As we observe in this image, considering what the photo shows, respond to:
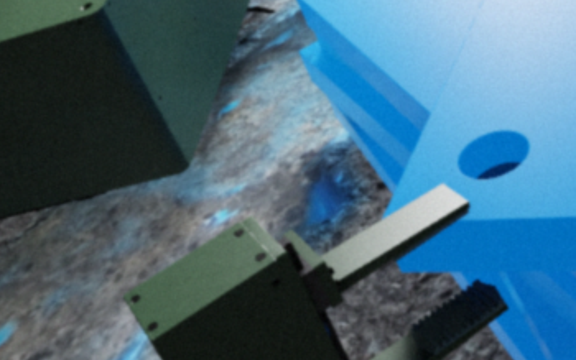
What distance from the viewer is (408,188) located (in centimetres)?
57.7

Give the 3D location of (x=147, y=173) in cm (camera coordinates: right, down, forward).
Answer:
(-14.0, -0.7, 106.7)

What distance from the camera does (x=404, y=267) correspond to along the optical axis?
57.8 cm

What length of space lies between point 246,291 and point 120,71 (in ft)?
1.838

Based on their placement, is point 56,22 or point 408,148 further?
point 56,22

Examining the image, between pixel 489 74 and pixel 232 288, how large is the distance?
0.805ft

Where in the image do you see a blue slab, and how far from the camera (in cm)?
(545, 323), 66.4 cm

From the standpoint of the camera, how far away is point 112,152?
1.056 metres

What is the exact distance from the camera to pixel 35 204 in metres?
1.115

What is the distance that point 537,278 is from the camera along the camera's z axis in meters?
0.667

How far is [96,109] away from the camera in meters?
1.026

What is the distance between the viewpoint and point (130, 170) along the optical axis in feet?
3.501

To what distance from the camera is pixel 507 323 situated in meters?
0.728

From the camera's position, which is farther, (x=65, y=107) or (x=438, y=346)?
(x=65, y=107)

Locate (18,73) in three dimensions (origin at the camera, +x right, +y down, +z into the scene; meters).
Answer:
(-0.254, -0.101, 1.013)

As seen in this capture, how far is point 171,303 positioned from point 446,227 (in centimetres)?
13.9

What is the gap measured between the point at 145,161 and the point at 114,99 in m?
0.076

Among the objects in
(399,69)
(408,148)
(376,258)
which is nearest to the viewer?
(376,258)
